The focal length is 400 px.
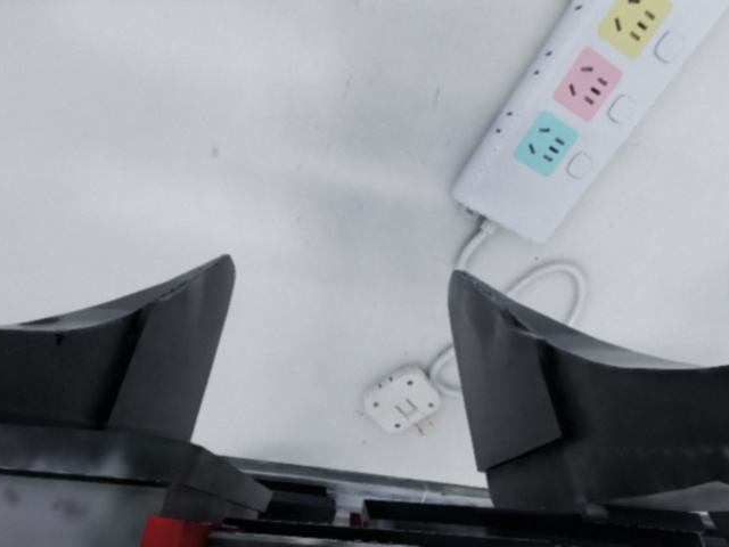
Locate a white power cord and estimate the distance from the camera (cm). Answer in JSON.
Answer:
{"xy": [538, 272], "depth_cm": 35.4}

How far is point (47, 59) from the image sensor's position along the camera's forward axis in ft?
0.818

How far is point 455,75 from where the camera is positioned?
0.940 ft

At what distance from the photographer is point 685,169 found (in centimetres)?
33.7

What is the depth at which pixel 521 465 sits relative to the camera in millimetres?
100

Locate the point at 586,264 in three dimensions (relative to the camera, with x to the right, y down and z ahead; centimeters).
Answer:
(19.4, -0.7, 36.4)

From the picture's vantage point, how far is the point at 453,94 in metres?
0.291

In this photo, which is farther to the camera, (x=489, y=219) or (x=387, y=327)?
(x=387, y=327)

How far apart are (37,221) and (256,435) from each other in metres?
0.278

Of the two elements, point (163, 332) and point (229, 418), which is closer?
point (163, 332)

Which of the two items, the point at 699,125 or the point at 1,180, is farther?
the point at 699,125

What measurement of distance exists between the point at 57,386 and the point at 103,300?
1.012 ft

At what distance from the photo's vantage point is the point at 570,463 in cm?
8.0

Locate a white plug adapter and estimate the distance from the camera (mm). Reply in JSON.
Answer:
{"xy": [417, 399], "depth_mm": 386}

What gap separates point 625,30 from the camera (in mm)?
260

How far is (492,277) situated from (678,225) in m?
0.160

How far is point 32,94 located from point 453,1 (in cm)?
29.3

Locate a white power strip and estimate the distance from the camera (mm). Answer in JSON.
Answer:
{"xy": [598, 63], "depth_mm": 266}

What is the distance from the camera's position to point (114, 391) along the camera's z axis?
0.269 feet

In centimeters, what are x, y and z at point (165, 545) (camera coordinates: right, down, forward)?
(-1.5, 2.0, 2.8)
